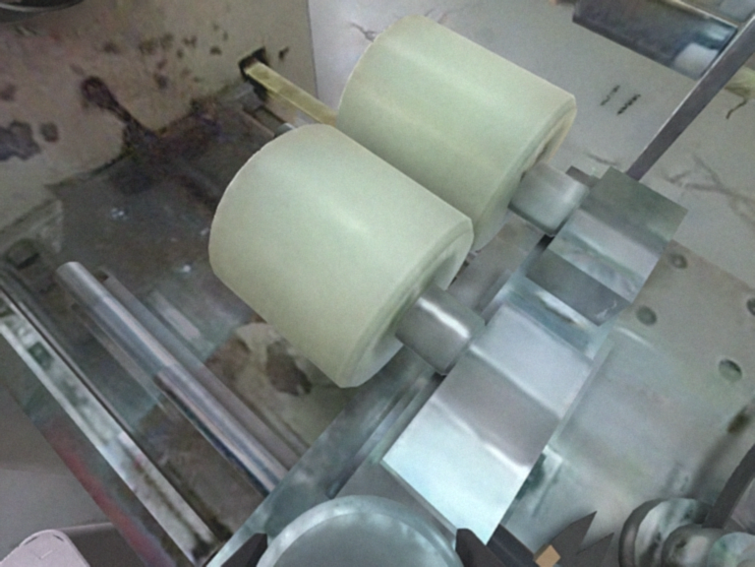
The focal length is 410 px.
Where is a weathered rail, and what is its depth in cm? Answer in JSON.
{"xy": [34, 371], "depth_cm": 33.2}
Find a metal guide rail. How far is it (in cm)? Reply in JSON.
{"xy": [259, 451], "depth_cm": 27.9}
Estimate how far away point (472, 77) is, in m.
0.138
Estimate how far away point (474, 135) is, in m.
0.135
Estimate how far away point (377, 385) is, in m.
0.259
